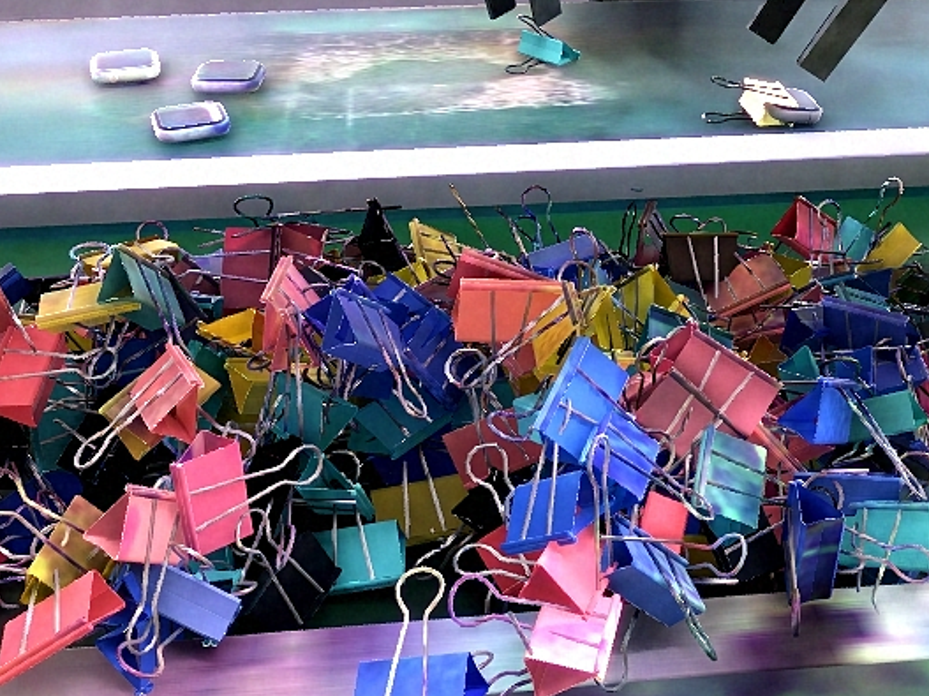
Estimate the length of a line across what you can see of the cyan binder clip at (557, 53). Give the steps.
True span ~ 4.8 cm
Opposite edges: (520, 45), (579, 59)
Apparent span = sqrt((579 - 520)**2 + (59 - 45)**2) = 61 px
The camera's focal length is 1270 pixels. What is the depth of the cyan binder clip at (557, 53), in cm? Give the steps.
Depth = focal length * true span / apparent span = 1270 * 4.8 / 61 = 99.9 cm
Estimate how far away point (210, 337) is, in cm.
54.8
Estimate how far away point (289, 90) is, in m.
0.943
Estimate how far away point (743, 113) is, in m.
0.901
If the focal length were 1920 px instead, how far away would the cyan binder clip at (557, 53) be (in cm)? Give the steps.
Depth = focal length * true span / apparent span = 1920 * 4.8 / 61 = 151.1 cm
